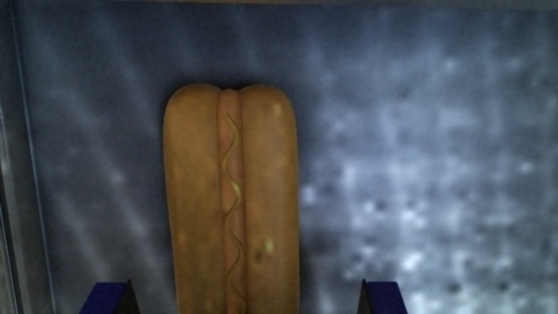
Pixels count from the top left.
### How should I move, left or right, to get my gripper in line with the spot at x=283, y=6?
Right.

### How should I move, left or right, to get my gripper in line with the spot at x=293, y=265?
Right.

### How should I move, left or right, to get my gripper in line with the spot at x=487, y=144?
Right.

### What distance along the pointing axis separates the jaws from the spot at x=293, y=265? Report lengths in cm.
Approx. 1.3 centimeters.

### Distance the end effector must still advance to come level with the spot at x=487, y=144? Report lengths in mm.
Approx. 49 millimeters.

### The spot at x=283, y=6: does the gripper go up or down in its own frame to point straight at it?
Up.

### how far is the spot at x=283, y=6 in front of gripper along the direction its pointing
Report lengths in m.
Approx. 0.066 meters.

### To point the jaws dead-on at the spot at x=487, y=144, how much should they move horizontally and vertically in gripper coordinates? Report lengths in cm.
Right by 10.0 centimeters, up by 3.6 centimeters.

